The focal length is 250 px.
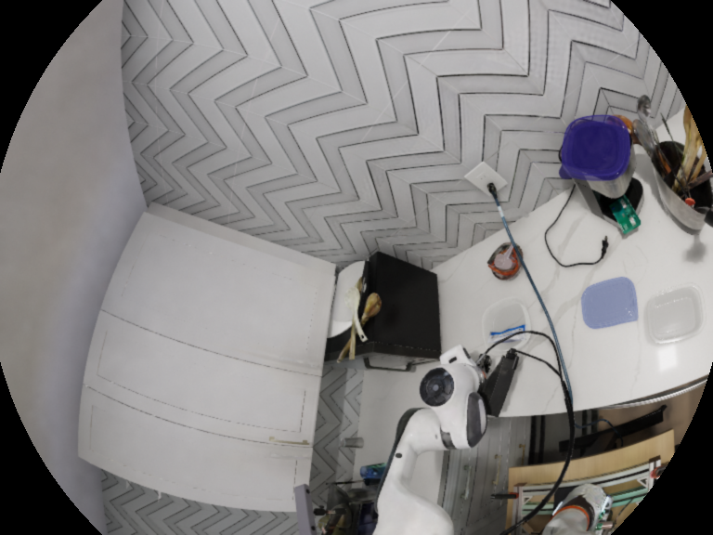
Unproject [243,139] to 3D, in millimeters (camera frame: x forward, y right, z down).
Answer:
(596, -313, -354)

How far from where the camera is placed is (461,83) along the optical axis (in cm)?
40.9

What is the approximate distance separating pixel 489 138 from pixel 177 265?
3.639ft

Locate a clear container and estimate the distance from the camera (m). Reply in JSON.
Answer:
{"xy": [500, 312], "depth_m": 0.730}

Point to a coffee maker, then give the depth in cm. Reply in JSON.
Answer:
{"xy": [596, 201], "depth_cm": 41.0}

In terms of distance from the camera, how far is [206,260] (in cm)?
88.0

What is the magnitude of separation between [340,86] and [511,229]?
0.716m

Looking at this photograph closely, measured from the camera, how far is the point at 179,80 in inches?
15.90

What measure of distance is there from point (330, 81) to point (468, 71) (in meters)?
0.297

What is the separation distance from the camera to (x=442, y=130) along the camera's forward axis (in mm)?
529

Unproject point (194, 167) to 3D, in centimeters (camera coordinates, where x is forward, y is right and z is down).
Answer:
(68.3, -54.1, -33.3)

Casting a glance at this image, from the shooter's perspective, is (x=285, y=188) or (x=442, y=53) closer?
(x=442, y=53)

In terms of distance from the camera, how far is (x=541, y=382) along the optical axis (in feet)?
1.697

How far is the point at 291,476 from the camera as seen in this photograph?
710 millimetres

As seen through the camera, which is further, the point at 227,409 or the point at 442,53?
the point at 227,409

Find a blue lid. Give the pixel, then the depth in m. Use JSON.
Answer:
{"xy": [606, 304], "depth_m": 0.411}

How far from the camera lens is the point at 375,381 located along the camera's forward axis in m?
1.240

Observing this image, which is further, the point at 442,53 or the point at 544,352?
the point at 544,352

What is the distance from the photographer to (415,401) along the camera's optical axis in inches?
36.82

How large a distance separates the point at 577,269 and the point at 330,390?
1.228 metres

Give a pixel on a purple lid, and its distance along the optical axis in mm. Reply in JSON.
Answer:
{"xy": [592, 150], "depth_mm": 322}
